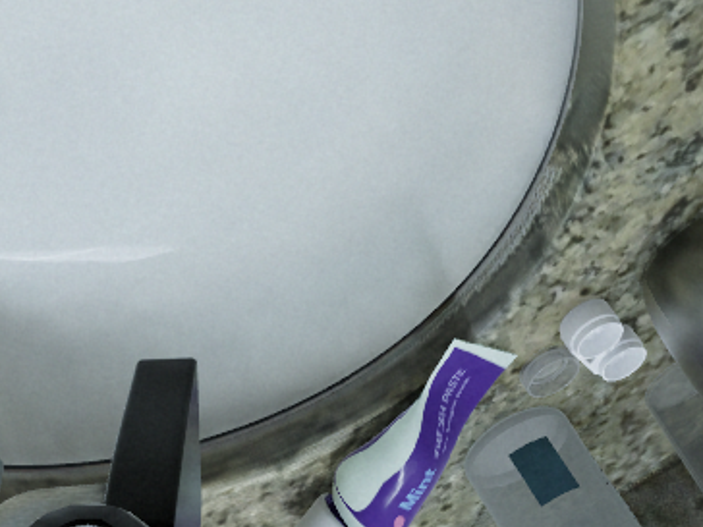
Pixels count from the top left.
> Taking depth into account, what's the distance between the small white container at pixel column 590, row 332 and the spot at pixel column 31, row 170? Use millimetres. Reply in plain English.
Roughly 275 mm in a straight line.
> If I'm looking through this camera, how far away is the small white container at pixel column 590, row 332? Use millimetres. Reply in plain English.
The camera is 604 mm from the small white container at pixel column 590, row 332.
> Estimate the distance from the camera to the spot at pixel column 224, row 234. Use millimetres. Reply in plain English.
649 mm or so.
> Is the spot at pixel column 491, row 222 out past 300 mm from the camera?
yep
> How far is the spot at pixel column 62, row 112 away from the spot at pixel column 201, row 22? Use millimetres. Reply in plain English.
Approximately 80 mm.
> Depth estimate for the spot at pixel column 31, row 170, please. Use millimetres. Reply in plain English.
The camera is 608 mm from the spot at pixel column 31, row 170.
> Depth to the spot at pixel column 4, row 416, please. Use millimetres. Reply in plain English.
Roughly 582 mm from the viewpoint.
